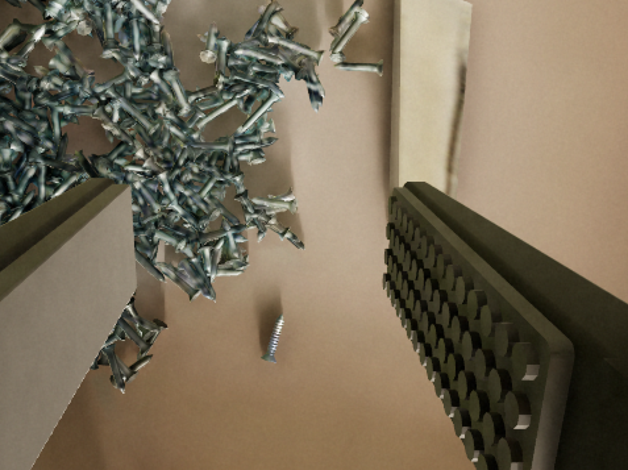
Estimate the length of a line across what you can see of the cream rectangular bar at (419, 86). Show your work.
Physical size ≈ 2.8 cm
Edges: (392, 85), (464, 90)
Apparent size = √((464 - 392)² + (90 - 85)²) = 72 px
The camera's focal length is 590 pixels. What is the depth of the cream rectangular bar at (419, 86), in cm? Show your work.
Distance = focal length × physical size / apparent size = 590 × 2.8 / 72 = 22.9 cm
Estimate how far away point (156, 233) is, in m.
0.24
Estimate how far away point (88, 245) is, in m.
0.08
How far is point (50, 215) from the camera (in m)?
0.08
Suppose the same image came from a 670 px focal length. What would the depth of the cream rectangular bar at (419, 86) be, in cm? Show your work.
Distance = focal length × physical size / apparent size = 670 × 2.8 / 72 = 26.1 cm
